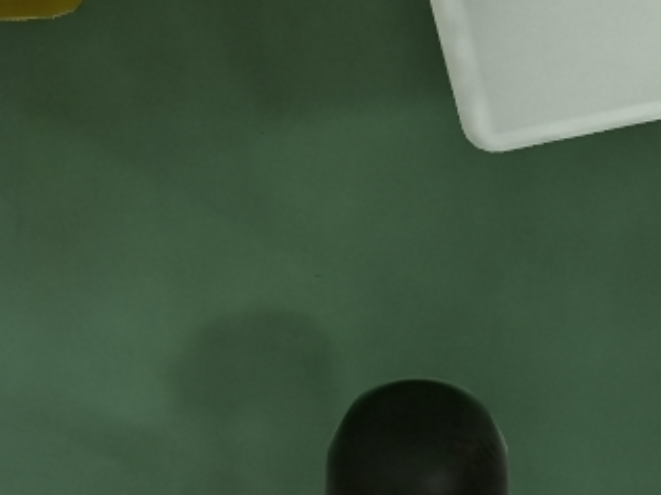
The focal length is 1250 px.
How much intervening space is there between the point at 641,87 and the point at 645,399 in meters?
0.097

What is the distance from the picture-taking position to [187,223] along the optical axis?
0.607ft

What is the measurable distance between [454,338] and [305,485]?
0.040 meters

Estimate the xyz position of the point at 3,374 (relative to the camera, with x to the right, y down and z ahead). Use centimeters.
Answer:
(-5.2, 2.0, 20.3)

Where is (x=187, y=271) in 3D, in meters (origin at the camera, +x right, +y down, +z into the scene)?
(-0.021, 0.004, 0.190)

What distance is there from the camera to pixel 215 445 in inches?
8.21

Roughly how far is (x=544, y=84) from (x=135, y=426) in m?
0.117

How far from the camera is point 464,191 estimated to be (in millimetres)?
179

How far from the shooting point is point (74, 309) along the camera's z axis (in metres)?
0.195

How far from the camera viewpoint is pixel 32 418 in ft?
0.682

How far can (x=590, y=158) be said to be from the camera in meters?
0.174

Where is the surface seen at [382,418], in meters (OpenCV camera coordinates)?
(0.006, 0.019, 0.138)

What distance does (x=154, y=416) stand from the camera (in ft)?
0.675

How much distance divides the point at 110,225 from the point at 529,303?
0.208 ft

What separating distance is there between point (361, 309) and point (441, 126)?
0.034 metres

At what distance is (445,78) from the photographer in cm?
16.9

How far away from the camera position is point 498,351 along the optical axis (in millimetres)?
194

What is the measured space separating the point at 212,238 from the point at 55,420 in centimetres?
4.6
